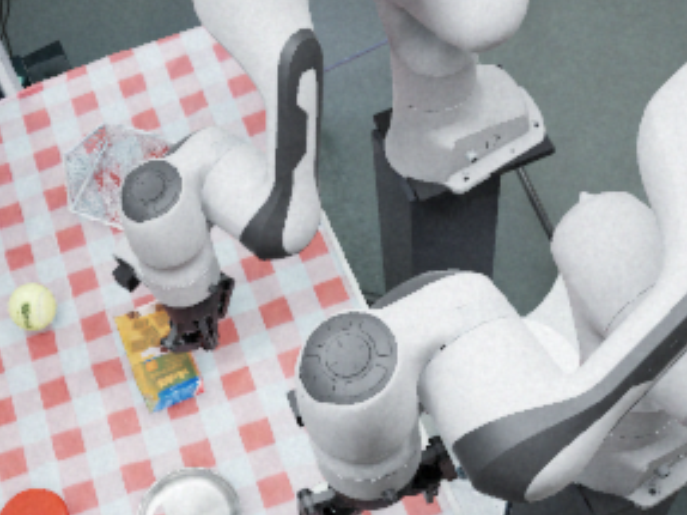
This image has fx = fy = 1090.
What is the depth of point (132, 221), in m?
1.130
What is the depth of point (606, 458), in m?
1.232
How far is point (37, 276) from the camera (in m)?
1.596
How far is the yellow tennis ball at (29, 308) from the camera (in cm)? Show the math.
True size ~ 6.5 cm
Edges: (15, 323), (48, 290)
Size in pixels = sqrt((48 - 15)**2 + (323 - 290)**2) = 47 px
Distance from the camera = focal length * true size / size in pixels = 1090 * 6.5 / 47 = 150.7 cm
